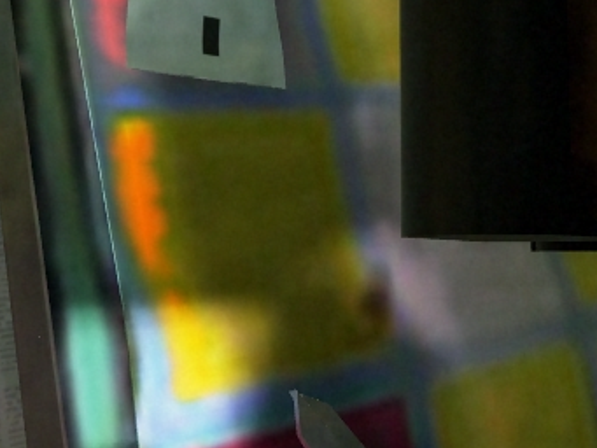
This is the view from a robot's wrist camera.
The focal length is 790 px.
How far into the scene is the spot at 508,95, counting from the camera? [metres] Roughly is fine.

About 0.05 metres.

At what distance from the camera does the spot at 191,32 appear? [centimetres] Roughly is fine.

Depth: 12 centimetres.

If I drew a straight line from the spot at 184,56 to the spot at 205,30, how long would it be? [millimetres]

Approximately 6 millimetres.

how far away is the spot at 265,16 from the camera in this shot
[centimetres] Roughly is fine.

The depth is 13 centimetres.

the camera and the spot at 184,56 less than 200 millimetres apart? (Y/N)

Y

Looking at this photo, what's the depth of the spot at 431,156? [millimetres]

Estimated at 47 millimetres.

